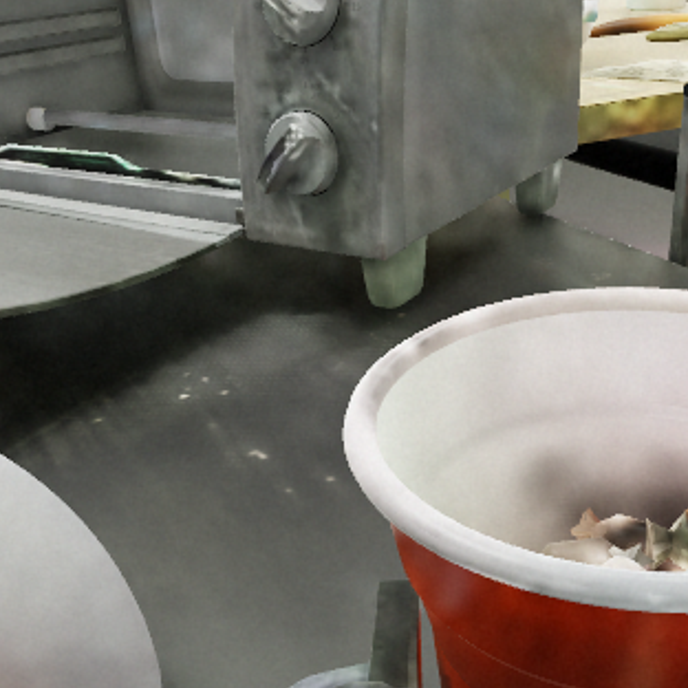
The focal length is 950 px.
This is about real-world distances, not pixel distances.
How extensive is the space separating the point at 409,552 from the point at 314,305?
0.36 meters

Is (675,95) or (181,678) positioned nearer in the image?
(181,678)

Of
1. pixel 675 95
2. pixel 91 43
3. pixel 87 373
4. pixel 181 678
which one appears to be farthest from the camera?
pixel 675 95

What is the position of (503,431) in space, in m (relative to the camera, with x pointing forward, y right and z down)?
(0.160, 0.027, 0.015)

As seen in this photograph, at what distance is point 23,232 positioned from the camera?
487 mm

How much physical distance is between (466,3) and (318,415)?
0.687 ft

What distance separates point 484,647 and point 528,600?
1.4 centimetres

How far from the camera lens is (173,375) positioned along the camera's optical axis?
408 millimetres

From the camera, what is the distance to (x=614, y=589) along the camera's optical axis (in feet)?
0.30

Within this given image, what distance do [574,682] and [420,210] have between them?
1.147 feet

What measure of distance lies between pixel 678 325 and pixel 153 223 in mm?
368

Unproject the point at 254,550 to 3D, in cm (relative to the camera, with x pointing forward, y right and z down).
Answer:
(28.6, -2.7, 6.3)

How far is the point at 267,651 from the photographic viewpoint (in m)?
0.24

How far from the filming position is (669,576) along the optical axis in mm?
92

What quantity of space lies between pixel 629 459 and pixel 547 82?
41.2cm

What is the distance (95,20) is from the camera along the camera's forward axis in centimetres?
72.8

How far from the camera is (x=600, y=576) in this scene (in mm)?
93

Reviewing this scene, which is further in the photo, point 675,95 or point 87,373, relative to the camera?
point 675,95

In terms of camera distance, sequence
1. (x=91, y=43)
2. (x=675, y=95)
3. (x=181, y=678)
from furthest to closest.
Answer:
1. (x=675, y=95)
2. (x=91, y=43)
3. (x=181, y=678)

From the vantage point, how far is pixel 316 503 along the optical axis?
30.7cm

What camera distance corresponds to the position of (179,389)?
15.55 inches

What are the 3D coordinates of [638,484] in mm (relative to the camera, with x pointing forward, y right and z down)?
(164, 52, 25)

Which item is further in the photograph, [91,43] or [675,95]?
[675,95]
